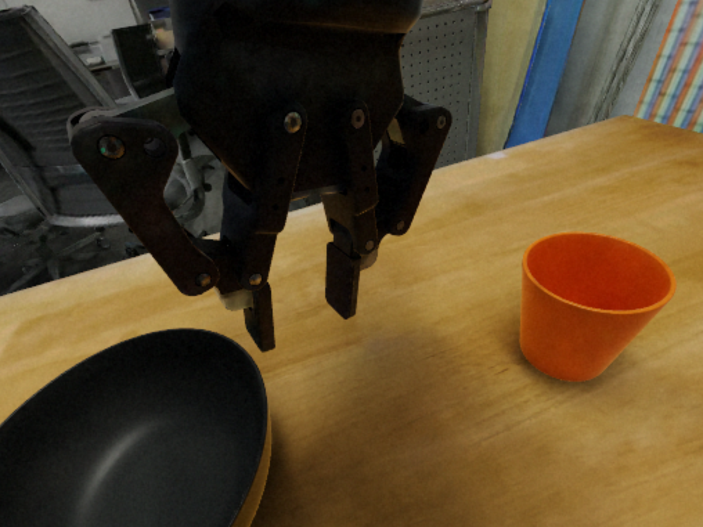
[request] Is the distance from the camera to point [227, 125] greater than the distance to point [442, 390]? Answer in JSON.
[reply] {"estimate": false}
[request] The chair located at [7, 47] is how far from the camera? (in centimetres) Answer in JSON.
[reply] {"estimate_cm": 90.0}
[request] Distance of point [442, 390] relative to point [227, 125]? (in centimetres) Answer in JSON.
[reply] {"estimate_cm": 22.6}
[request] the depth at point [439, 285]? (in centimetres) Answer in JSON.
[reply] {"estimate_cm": 34.0}
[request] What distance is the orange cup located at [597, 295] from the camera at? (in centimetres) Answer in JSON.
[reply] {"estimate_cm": 25.3}
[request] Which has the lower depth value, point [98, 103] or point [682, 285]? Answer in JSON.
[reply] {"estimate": "point [682, 285]"}
